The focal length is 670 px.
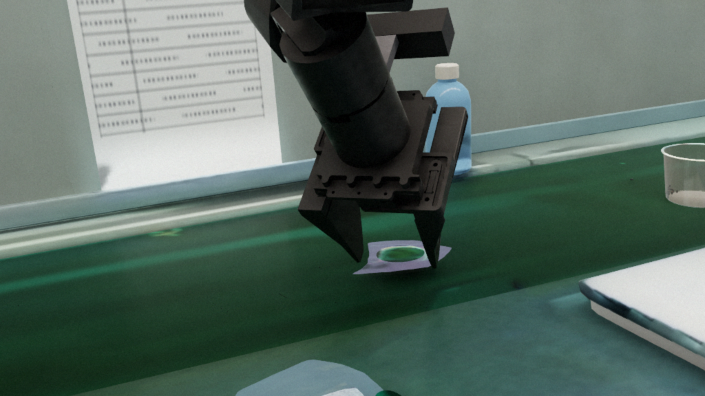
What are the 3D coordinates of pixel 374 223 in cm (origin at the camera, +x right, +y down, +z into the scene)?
(2.2, 2.6, 67.0)

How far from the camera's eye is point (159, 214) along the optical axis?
718 mm

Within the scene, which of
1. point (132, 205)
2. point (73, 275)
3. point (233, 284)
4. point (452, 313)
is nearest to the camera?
point (452, 313)

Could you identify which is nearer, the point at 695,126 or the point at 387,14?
the point at 387,14

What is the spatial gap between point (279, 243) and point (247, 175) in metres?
0.17

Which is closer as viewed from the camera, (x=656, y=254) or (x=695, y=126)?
(x=656, y=254)

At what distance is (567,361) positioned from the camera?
0.41 metres

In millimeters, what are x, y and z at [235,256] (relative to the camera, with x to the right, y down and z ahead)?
(-107, 54, 609)

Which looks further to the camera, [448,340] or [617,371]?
[448,340]

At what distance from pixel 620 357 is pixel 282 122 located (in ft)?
1.59

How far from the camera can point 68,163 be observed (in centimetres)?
71.1

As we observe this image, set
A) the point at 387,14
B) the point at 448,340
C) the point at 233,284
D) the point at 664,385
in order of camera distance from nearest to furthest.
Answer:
the point at 664,385 < the point at 448,340 < the point at 387,14 < the point at 233,284

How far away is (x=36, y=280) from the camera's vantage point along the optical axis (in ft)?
1.92

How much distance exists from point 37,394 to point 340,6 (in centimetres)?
29.8

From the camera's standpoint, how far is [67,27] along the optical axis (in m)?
0.68

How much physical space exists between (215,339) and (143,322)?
68mm

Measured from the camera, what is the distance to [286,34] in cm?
41.7

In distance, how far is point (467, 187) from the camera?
770 millimetres

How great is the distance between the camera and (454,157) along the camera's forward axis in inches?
18.98

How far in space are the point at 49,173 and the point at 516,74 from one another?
579 millimetres

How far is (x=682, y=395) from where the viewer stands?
368 mm

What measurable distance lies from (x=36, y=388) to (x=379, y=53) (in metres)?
0.30

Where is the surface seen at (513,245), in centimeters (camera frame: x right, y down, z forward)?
(14.3, 4.2, 59.1)
